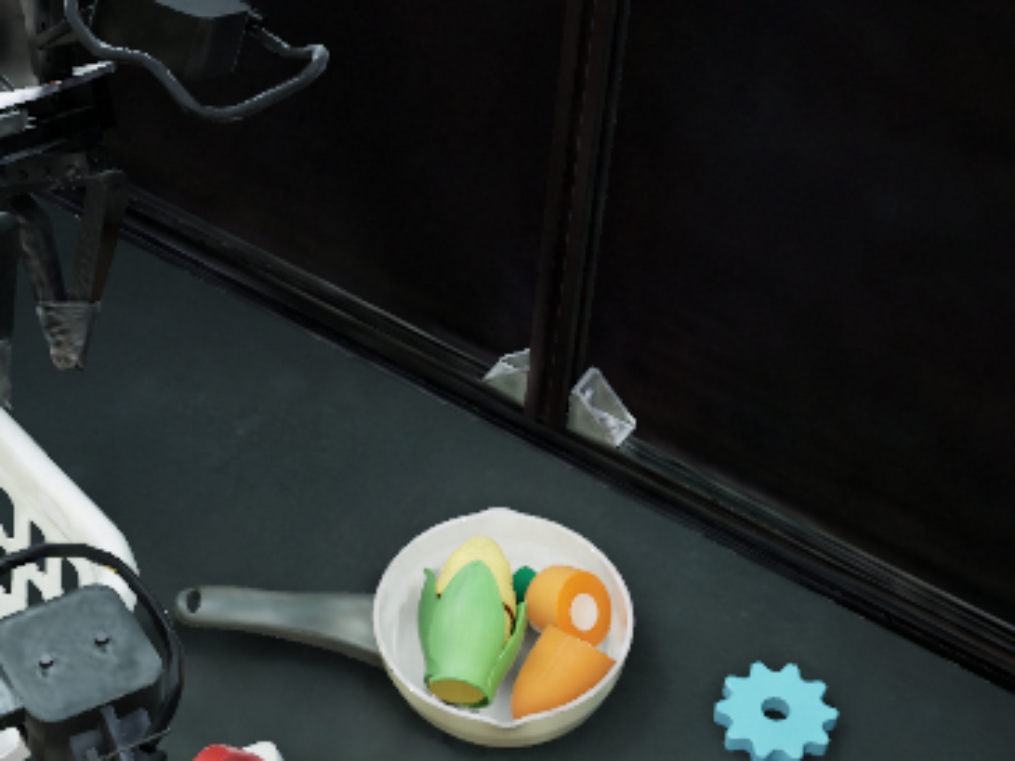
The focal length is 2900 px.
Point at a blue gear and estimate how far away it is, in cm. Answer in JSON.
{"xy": [748, 692], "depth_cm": 130.6}
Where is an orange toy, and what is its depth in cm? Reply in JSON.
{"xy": [567, 675], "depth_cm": 127.9}
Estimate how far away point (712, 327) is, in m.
1.312
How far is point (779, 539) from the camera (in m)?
1.351
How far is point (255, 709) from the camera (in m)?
1.315
